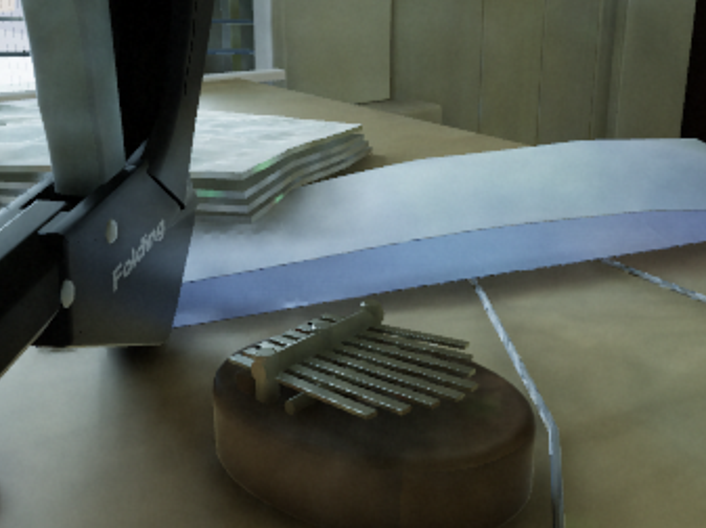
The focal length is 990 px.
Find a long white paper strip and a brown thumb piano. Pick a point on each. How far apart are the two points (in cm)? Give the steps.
Long white paper strip: at (340, 208), depth ≈ 33.2 cm
Brown thumb piano: at (466, 457), depth ≈ 17.8 cm
Gap in the image plane ≈ 7.0 cm
Depth gap = 33.2 - 17.8 = 15.4 cm
Distance = √(gap in the image plane² + depth gap²) = √(7.0² + 15.4²) = 16.9 cm
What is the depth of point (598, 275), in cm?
32.3
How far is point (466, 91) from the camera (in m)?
0.893
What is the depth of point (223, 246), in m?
0.307
